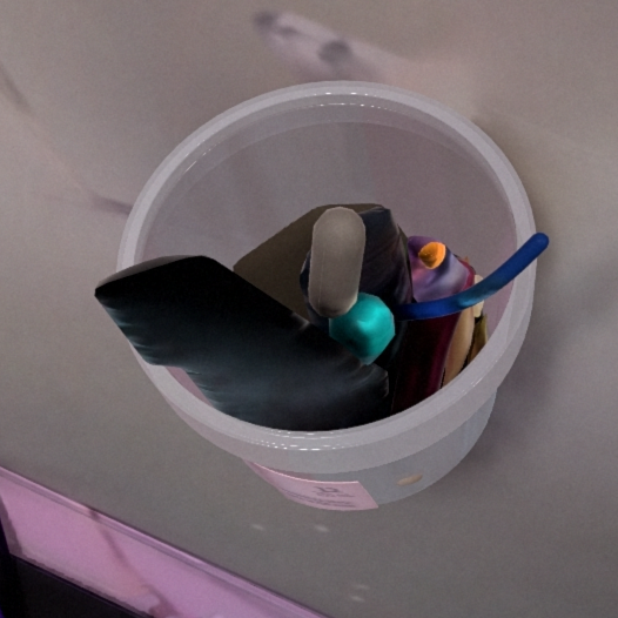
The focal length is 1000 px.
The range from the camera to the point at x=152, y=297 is 15 cm.
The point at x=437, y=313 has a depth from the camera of 22 cm.
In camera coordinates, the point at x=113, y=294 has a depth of 15 cm.
